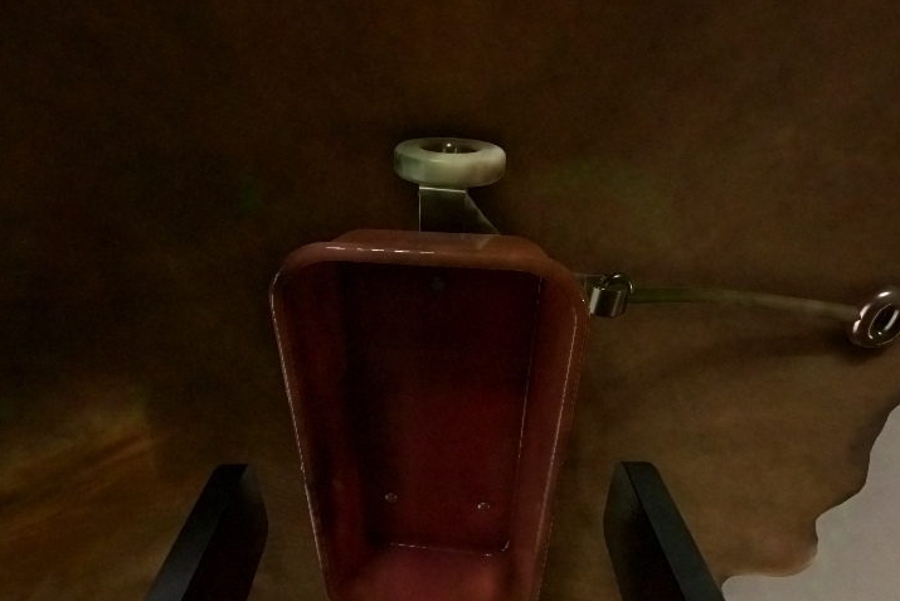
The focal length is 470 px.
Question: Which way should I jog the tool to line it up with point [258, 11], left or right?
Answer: Left.

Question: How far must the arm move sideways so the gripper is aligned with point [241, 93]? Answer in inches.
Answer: Left by 1.4 in.

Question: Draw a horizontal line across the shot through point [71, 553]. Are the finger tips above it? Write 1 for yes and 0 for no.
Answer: 1.

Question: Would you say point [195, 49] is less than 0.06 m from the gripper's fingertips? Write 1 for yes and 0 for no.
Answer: 0

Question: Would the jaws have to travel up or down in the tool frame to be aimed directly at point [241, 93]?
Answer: Up.

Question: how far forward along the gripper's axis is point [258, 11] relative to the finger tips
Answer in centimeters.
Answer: 1.8 cm.

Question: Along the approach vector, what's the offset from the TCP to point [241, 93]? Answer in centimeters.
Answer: 2.2 cm.

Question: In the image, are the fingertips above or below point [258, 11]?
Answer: Below.

